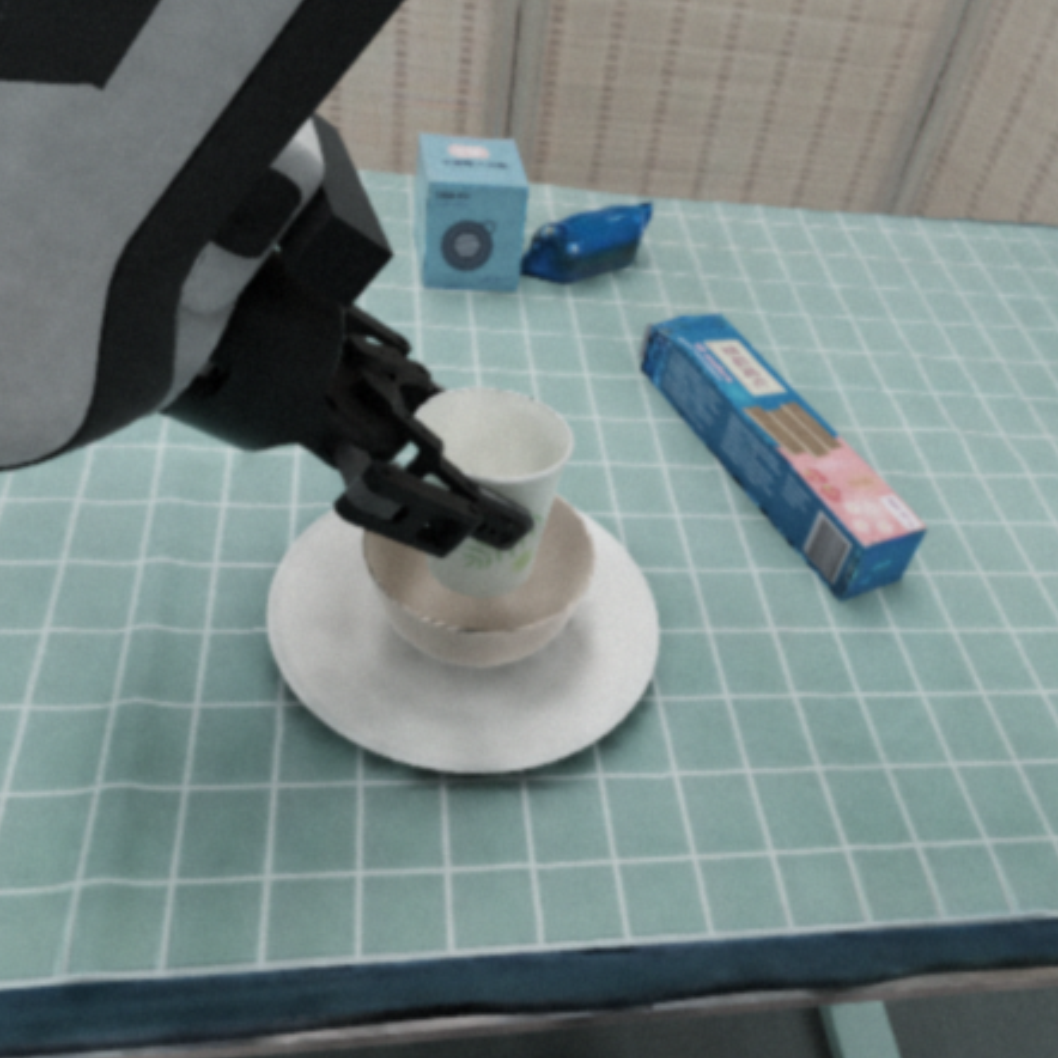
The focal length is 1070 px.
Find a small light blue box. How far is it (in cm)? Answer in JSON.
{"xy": [463, 171], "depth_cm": 75.0}
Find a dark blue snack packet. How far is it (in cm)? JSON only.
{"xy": [573, 259], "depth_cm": 81.5}
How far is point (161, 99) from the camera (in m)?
0.17
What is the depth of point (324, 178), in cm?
35.5
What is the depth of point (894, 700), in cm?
60.0
